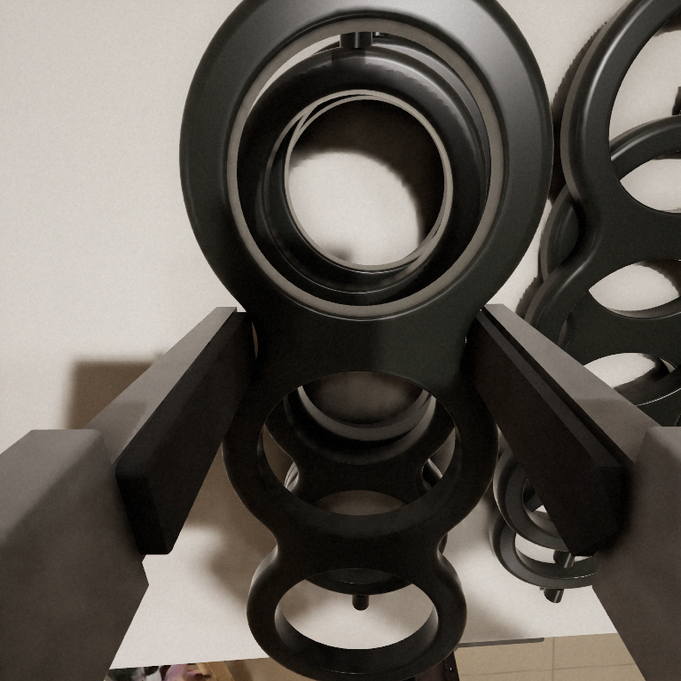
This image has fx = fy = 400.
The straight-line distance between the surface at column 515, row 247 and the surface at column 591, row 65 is 2.2in.
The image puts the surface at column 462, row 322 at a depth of 2.9in.
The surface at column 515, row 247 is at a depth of 2.6in.
